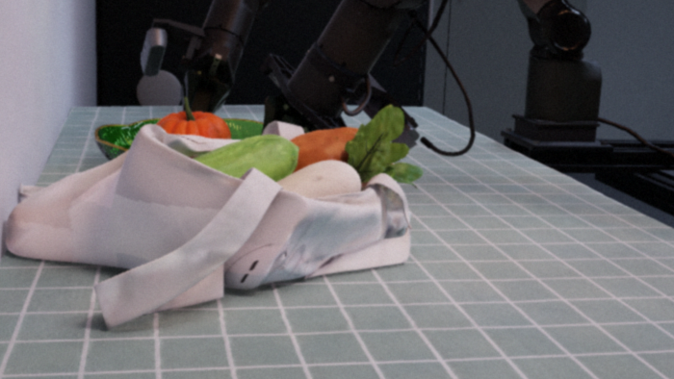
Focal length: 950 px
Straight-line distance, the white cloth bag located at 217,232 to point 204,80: 59.8 cm.
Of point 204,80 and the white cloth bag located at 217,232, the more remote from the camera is point 204,80.
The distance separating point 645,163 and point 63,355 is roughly 94.0 cm.
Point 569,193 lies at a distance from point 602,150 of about 26.0 cm.
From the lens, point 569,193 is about 99.4 cm away.
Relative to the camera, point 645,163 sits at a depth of 126.0 cm.
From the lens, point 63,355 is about 51.7 cm away.
